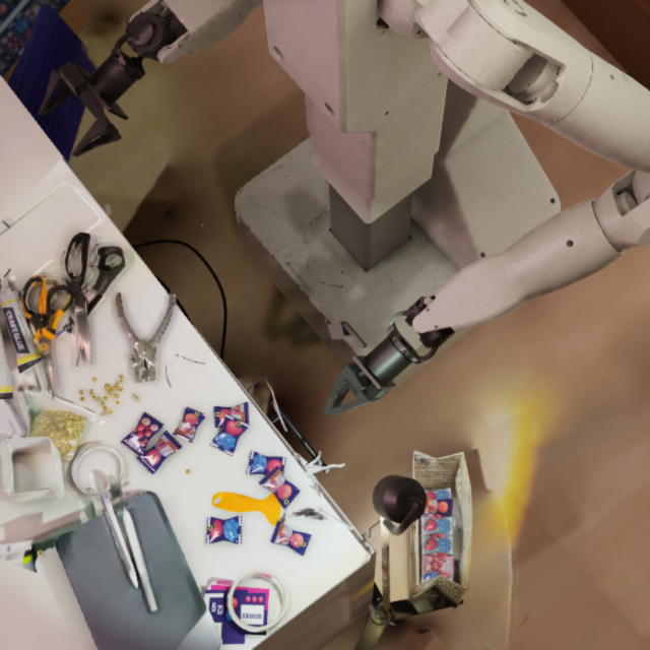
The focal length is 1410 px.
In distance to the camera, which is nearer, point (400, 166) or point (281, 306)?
point (400, 166)

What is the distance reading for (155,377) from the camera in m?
2.273

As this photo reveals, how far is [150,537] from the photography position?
2.163m

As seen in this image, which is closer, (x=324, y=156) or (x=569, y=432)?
(x=324, y=156)

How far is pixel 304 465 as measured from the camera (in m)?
2.236

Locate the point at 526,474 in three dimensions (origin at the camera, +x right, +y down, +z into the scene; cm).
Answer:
(42.5, 31.5, 297.4)

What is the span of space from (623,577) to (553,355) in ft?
1.613

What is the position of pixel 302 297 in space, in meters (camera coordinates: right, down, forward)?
(-0.047, -0.057, 2.893)

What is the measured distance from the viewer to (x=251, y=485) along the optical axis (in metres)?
2.221

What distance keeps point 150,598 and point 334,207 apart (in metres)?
0.932

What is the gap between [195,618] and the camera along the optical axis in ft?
6.967

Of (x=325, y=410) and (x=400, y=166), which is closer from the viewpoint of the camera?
(x=325, y=410)

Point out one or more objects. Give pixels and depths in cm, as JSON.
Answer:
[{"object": "scissors", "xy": [80, 301], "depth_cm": 231.2}, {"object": "white pen cup", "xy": [28, 482], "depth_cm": 222.6}, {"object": "candy packet", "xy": [230, 435], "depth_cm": 223.3}, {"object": "dark purple packet", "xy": [153, 464], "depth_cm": 222.3}]

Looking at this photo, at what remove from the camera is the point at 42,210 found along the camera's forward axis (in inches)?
93.61

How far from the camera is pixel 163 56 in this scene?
7.223 ft

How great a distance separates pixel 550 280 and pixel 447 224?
673 mm

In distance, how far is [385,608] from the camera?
8.812ft

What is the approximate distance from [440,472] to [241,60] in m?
1.128
